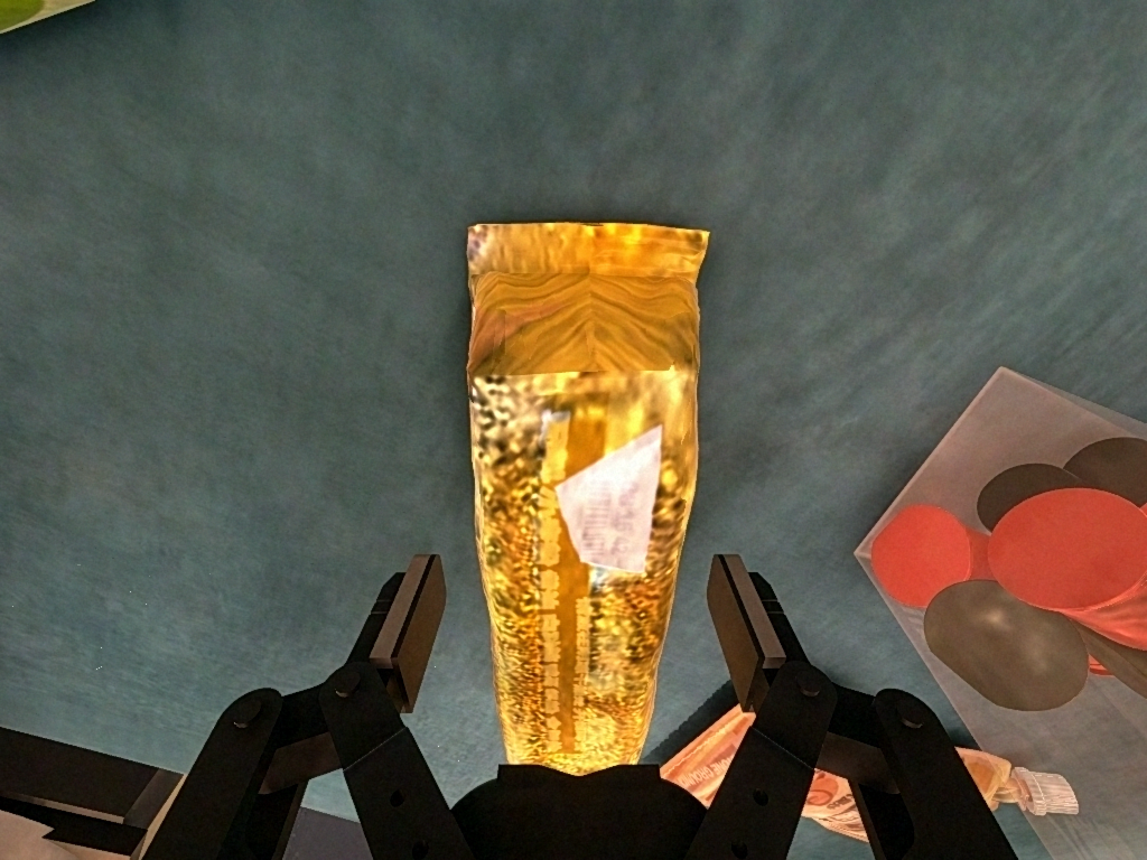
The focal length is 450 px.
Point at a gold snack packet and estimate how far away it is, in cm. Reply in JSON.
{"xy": [594, 629], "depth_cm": 12.1}
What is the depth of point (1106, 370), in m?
0.14
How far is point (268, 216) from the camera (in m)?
0.12
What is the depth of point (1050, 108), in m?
0.11
